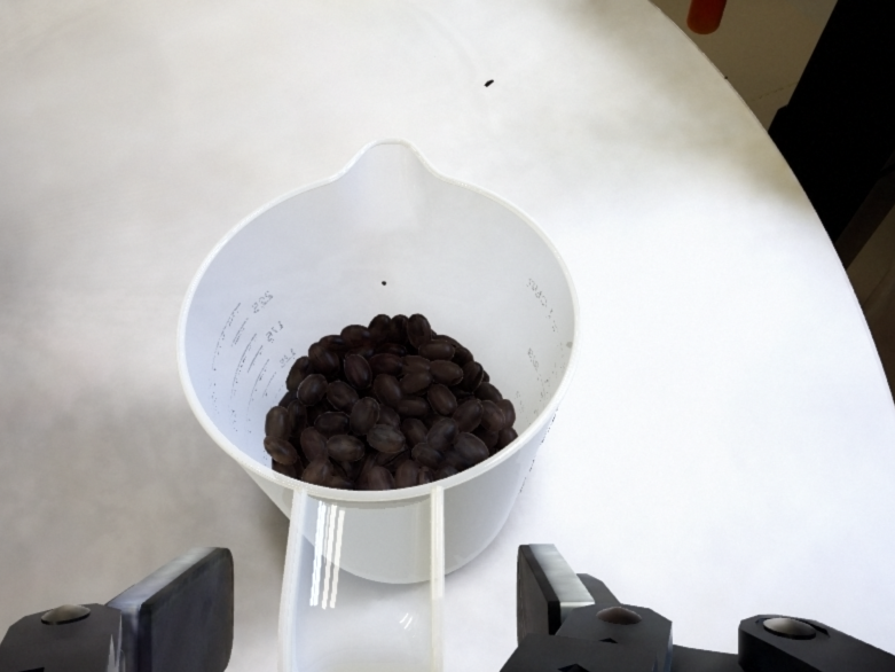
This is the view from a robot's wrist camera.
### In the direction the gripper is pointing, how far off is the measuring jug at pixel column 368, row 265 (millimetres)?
Something like 54 millimeters.

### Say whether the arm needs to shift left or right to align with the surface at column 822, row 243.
Right, I think.

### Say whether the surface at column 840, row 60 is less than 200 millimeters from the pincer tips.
No

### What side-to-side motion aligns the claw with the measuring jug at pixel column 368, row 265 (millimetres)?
Just about 7 millimeters to the left.

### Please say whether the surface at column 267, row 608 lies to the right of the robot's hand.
No

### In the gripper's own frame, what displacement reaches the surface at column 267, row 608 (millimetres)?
Move 36 millimeters to the left, 25 millimeters down and 60 millimeters forward.

